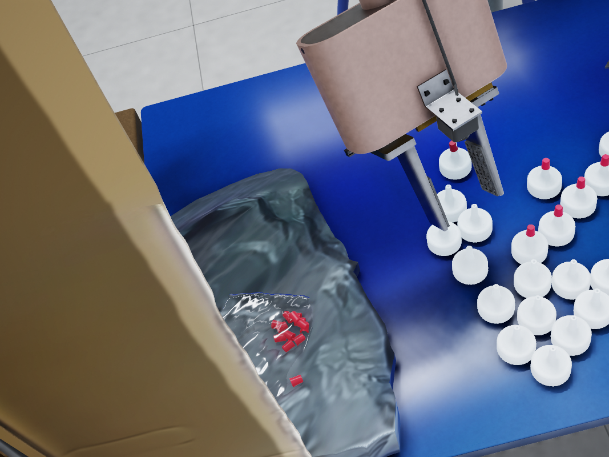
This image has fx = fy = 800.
What distance is the white spout cap near x=475, y=267 from the camera at? Roughly is fine. Tell me briefly.
=> From where the picture was taken, the white spout cap near x=475, y=267 is about 74cm away.
What distance is the spot at pixel x=284, y=83 from the camera at? Roughly is fine. Tell me briefly.
=> From where the picture was taken, the spot at pixel x=284, y=83 is about 96cm away.
What distance is the spot at pixel x=131, y=388 from the camera at? Roughly is fine. Tell me briefly.
=> From where the picture was taken, the spot at pixel x=131, y=388 is about 46cm away.
What distance is the spot at pixel x=183, y=267 from the camera at? Roughly is fine. Tell me briefly.
=> From where the picture was taken, the spot at pixel x=183, y=267 is about 37cm away.
What distance is the spot at pixel x=518, y=147 from the camera at? Roughly is fine. Tell me briefly.
=> From where the picture was taken, the spot at pixel x=518, y=147 is about 83cm away.
What distance is the spot at pixel x=242, y=97 from the camera at? Roughly is fine. Tell me briefly.
=> From where the picture was taken, the spot at pixel x=242, y=97 is about 96cm away.
If you measured straight from the spot at pixel x=416, y=422 to the white spout cap near x=475, y=267 with a ruler, what would you get? Roughly is fine. Tell me briefly.
=> Straight-line distance, the spot at pixel x=416, y=422 to the white spout cap near x=475, y=267: 16cm.
